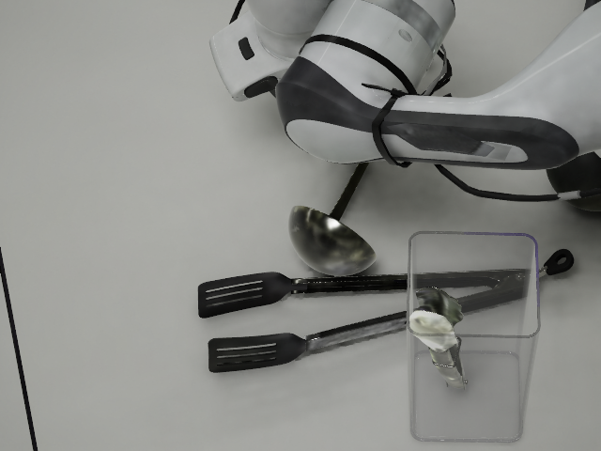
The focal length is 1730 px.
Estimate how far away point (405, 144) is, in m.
1.327
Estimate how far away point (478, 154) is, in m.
1.299
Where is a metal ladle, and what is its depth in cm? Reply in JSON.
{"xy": [344, 256], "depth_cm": 153.8}
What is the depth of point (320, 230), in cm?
153.2
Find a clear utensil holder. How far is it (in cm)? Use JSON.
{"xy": [452, 403], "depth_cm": 142.9}
